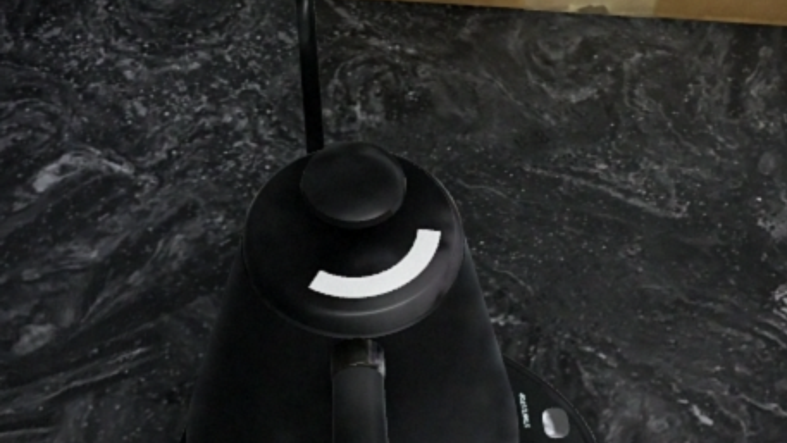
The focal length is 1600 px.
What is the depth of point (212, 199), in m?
0.820
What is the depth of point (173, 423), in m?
0.748
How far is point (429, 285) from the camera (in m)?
0.560
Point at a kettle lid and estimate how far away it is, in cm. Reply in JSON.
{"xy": [400, 240], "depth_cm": 56.8}
